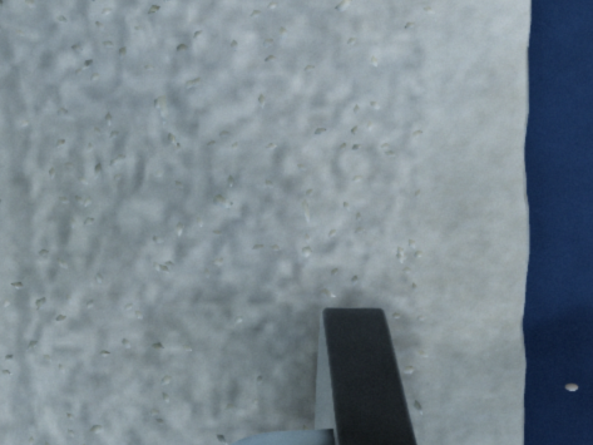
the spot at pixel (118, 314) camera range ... 17.4 centimetres
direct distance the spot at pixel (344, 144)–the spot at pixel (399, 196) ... 0.9 centimetres
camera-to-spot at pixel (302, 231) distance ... 17.2 centimetres
